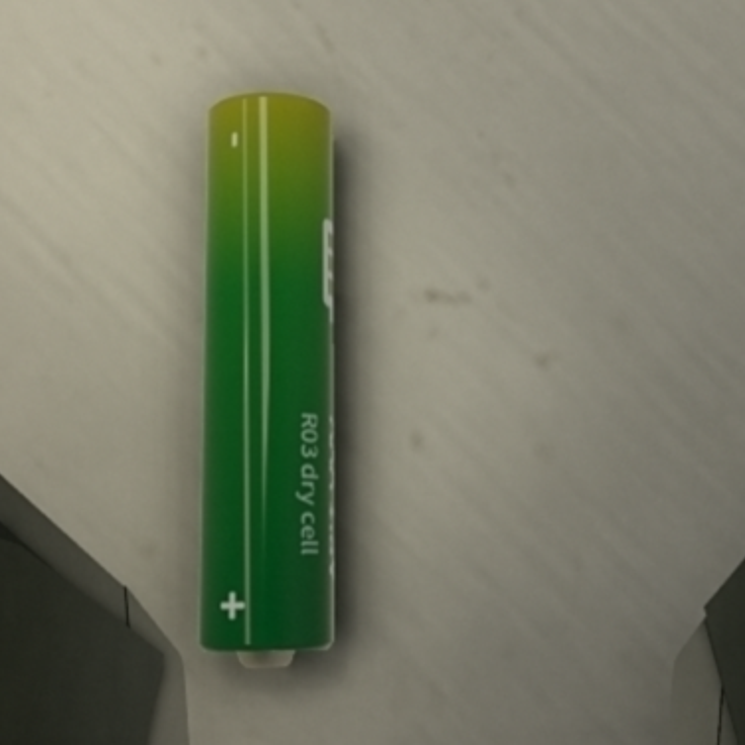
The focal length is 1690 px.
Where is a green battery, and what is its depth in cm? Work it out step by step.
Pixel: (277, 546)
Edges: (265, 92), (265, 667)
Size in pixels = 667 - 92 = 575 px
Physical size ≈ 4.4 cm
Distance from the camera = focal length · physical size / size in pixels = 1690 · 4.4 / 575 = 12.9 cm
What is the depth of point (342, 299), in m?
0.141
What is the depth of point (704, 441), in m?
0.139
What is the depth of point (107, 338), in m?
0.140
